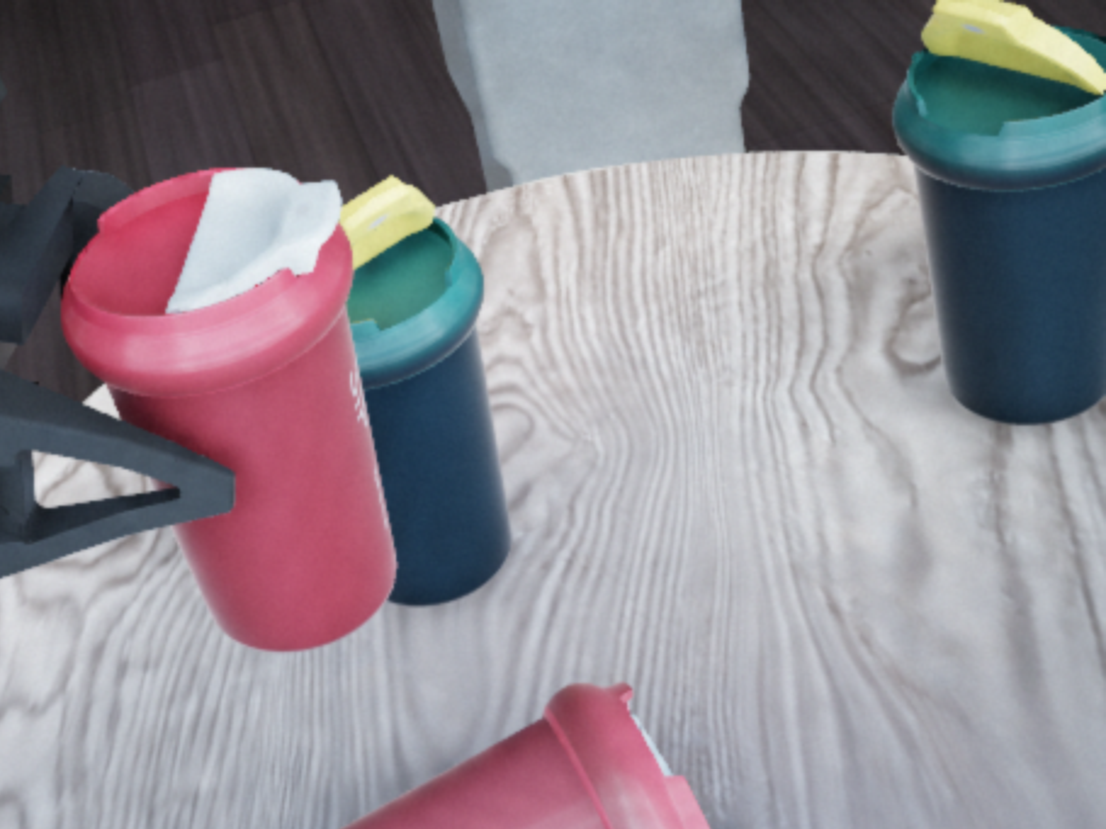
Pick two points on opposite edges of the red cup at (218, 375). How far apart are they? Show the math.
Physical size ≈ 15.1 cm
Endpoints: (190, 172), (258, 651)
Apparent size = √((258 − 190)² + (651 − 172)²) = 484 px
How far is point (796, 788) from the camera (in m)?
0.649
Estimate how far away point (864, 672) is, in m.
0.682
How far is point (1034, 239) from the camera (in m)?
0.698
